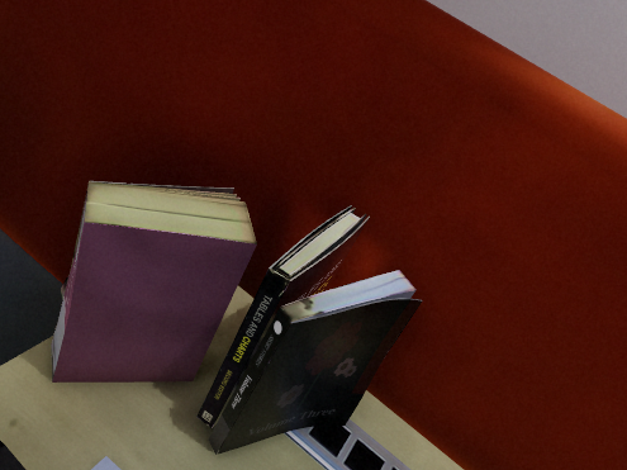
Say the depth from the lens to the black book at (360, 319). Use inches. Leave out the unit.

15.7

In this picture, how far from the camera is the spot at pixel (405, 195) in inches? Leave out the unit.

18.6

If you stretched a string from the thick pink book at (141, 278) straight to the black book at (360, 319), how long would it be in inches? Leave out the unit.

7.2

